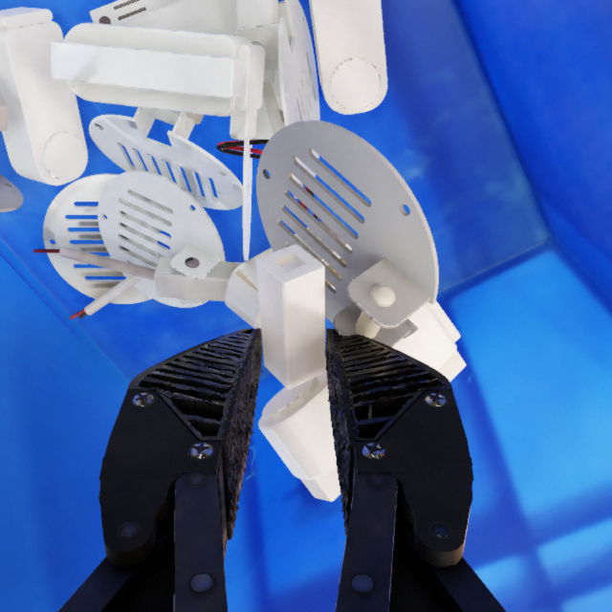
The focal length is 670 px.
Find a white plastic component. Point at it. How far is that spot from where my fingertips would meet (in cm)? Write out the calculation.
Where the fingertips would meet: at (293, 340), depth ≈ 20.7 cm
White plastic component: at (352, 66), depth ≈ 27.6 cm
Forward = object depth − fingertip depth = 27.6 − 20.7 = 6.9 cm
Right of the fingertips ≈ 2.3 cm
Down from the fingertips ≈ -10.9 cm
Distance = √(forward² + right² + down²) = √(6.9² + 2.3² + (-10.9)²) = 13.1 cm
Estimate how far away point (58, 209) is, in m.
0.336
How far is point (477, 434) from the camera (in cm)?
28.9
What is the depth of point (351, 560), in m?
0.111
